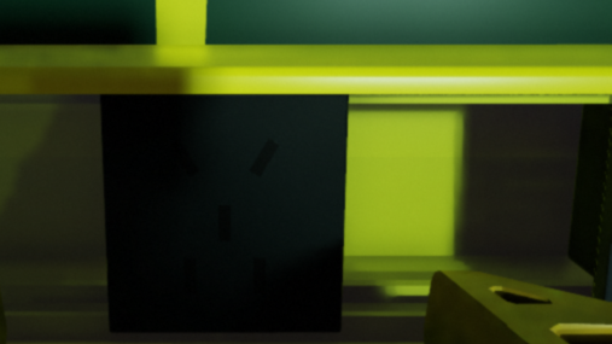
(1) Tell me how much farther the gripper must advance to line up with the surface at column 284, row 254. Give it in mm. Return JSON.
Solution: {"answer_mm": 22}
(2) you need to point at the surface at column 115, row 77 - up or down in your camera picture? Return JSON.
Solution: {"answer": "up"}
(3) hmm, the surface at column 284, row 254... left of my hand or right? Return JSON.
Solution: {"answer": "right"}
